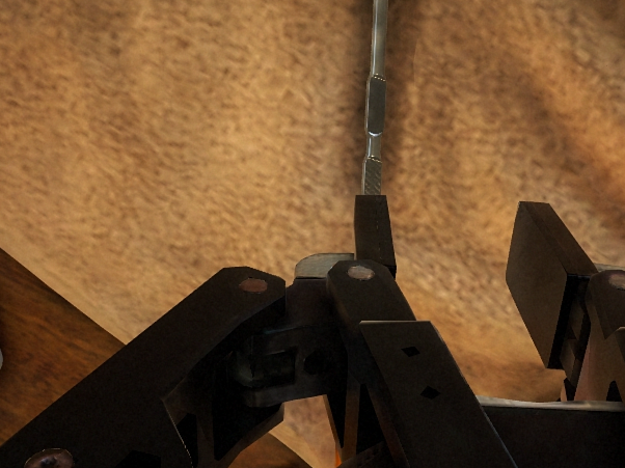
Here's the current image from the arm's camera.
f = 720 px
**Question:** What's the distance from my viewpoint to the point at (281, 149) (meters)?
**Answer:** 0.247

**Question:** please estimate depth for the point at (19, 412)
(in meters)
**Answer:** 0.291

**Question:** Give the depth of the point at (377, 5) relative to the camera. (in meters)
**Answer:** 0.236

